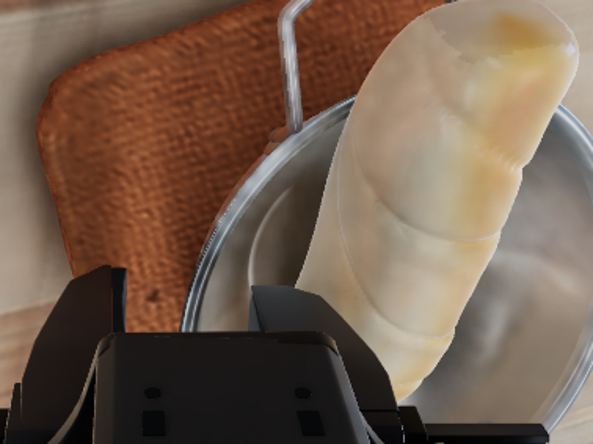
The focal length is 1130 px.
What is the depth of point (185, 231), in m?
0.22
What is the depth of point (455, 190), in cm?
18.0
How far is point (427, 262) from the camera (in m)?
0.19
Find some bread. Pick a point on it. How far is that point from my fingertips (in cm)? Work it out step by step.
Where the fingertips would meet: pixel (186, 330), depth ≈ 20.1 cm
Bread: pixel (474, 113), depth ≈ 17.1 cm
Forward = object depth - fingertip depth = 17.1 - 20.1 = -3.0 cm
Right of the fingertips ≈ 4.2 cm
Down from the fingertips ≈ -4.0 cm
Total distance = √(forward² + right² + down²) = √((-3.0)² + 4.2² + (-4.0)²) = 6.5 cm
